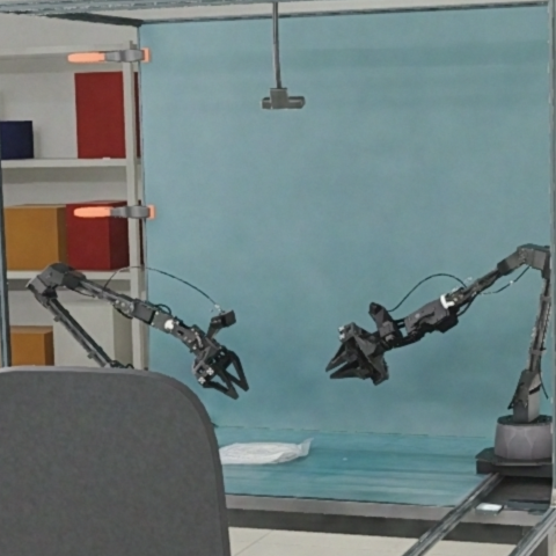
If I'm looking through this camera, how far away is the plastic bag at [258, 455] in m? 3.75
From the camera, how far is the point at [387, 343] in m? 3.62
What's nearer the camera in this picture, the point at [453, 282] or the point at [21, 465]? point at [21, 465]
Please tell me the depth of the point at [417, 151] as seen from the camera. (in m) 3.98
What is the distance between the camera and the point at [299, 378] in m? 4.14
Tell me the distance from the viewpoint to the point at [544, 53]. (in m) 3.85
